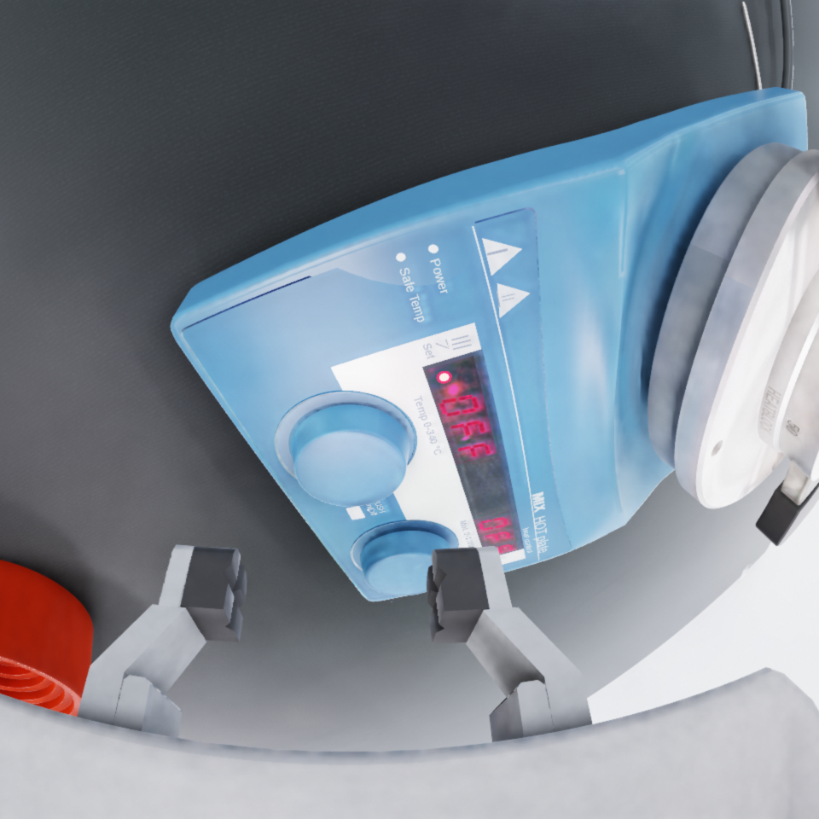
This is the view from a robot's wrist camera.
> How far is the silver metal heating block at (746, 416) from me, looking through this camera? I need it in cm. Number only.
11.5
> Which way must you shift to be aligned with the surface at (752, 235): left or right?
right
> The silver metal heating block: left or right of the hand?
right
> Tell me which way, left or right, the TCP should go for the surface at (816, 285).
right
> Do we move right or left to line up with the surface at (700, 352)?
right
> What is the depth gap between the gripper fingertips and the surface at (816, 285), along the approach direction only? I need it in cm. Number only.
3.4
